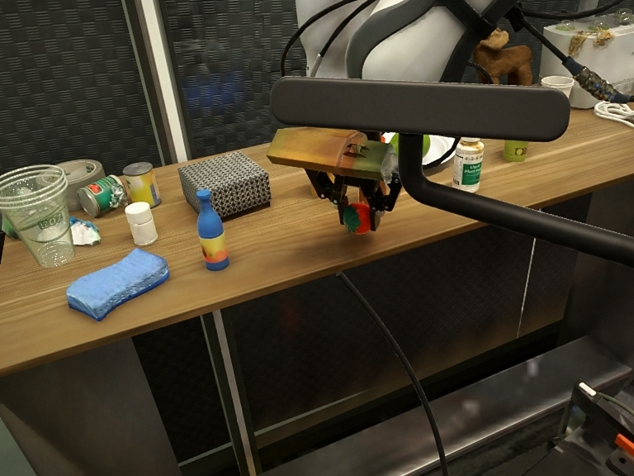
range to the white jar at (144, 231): 0.732 metres
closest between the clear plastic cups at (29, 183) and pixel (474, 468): The clear plastic cups at (29, 183)
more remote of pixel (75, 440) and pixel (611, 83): Pixel (611, 83)
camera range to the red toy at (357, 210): 0.689 metres
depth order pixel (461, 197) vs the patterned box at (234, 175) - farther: The patterned box at (234, 175)
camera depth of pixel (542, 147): 0.937 metres
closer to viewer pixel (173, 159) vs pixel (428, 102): Pixel (428, 102)
